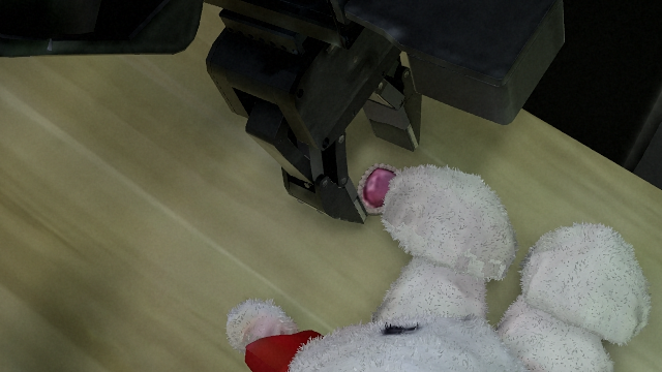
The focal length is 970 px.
Looking through the camera, the white teddy bear near column 412, row 322 is about 36 centimeters away.
Of the spot at pixel column 528, row 66 and the spot at pixel column 643, row 233, nearest the camera position is the spot at pixel column 528, row 66.
The spot at pixel column 609, row 300 lies at roughly 47 centimeters from the camera.
